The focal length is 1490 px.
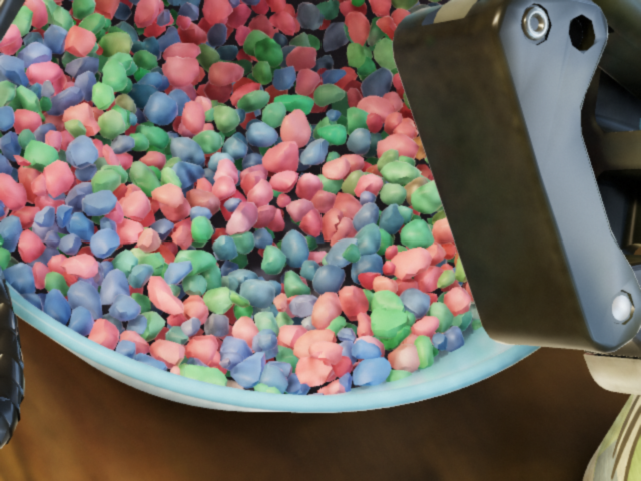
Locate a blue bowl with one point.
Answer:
[483, 349]

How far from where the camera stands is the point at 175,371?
12.10 inches

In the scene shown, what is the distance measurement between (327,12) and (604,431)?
0.127m

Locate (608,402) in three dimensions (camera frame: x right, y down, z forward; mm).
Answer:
(73, 41, 380)

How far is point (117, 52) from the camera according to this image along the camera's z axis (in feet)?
1.147

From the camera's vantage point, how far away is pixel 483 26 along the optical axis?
0.225 metres

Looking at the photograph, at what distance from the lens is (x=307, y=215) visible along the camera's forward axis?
1.127ft

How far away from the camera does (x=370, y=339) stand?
1.055 ft

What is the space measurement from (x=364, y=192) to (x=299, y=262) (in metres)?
0.022

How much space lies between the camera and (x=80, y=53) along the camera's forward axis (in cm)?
34.0

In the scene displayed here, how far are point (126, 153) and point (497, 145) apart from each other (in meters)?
0.129

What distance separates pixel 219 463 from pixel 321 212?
63 millimetres

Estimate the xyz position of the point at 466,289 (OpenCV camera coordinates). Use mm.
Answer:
(33, 11, 338)

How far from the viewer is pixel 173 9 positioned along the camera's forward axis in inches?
14.53

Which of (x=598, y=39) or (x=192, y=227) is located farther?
(x=192, y=227)

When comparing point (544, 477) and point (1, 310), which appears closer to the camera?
point (1, 310)

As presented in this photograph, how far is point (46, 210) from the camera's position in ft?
1.039
